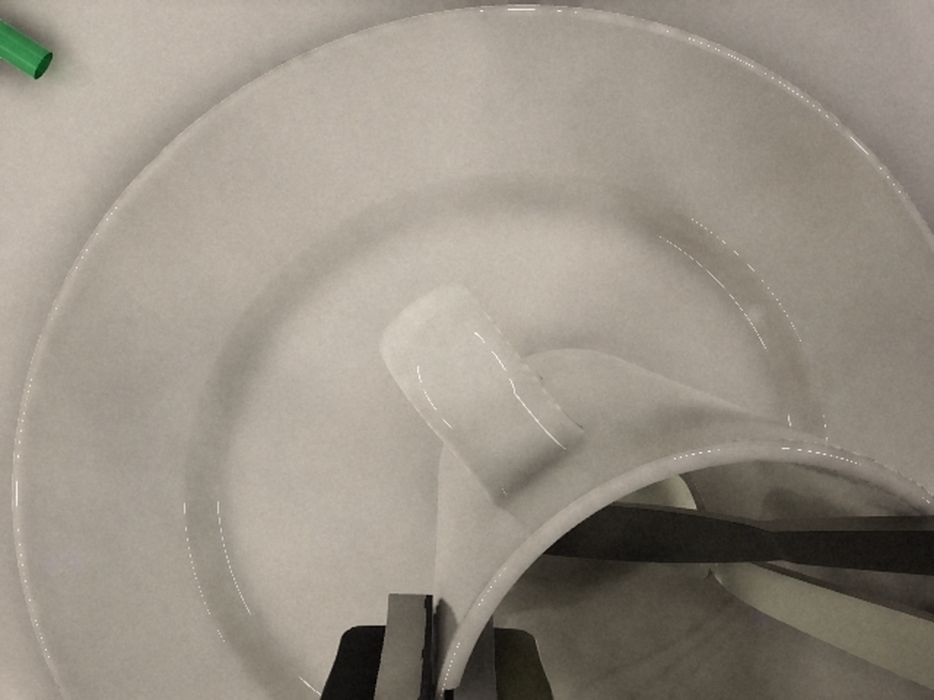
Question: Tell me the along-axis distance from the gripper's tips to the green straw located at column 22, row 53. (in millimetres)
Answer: Roughly 102 mm ahead of the tips.

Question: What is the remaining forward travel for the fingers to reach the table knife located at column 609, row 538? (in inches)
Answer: Something like 1.3 in.

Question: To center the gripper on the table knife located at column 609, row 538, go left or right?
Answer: Should be right.

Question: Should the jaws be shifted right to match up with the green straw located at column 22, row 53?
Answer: No

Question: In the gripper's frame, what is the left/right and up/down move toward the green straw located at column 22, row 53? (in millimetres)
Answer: It's 104 mm left and 100 mm up.

